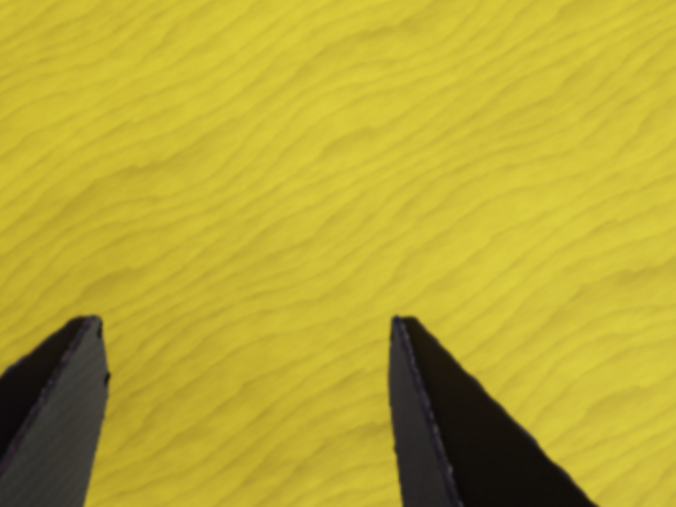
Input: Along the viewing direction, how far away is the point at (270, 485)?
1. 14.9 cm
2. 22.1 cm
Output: 2
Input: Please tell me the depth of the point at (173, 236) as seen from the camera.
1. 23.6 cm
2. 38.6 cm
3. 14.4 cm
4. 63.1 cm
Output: 1
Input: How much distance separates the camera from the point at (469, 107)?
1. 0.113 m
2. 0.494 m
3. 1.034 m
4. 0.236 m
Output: 4
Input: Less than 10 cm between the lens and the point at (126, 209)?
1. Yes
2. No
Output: 2
